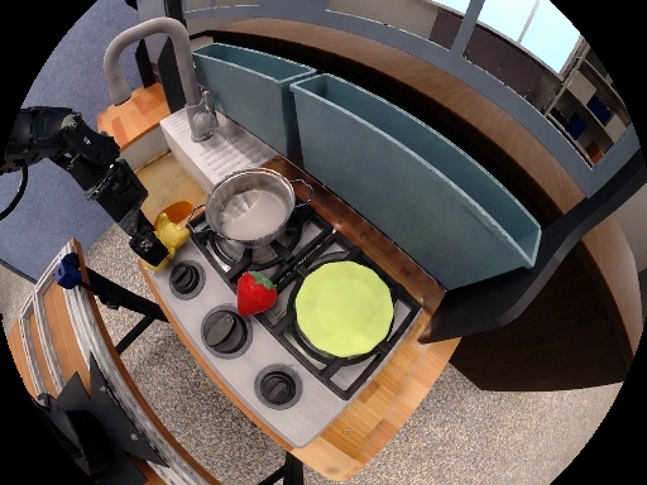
What depth does the camera see the yellow stuffed duck at (164, 233) at?
=> 225 millimeters.
I want to know how far the silver metal pot at (231, 205) is from the point at (186, 288).
=> 113 millimeters.
Depth estimate for the yellow green plate at (348, 308), please.
=> 214 millimeters.
What distance is the stove knob at (279, 382) from the camera at?
=> 179 millimeters.
Compute the norm of the vector from the stove knob at (279, 382) to the red strawberry at (258, 297).
=> 82 millimeters.
Let me know the depth of the faucet at (188, 81).
=> 252 millimeters.
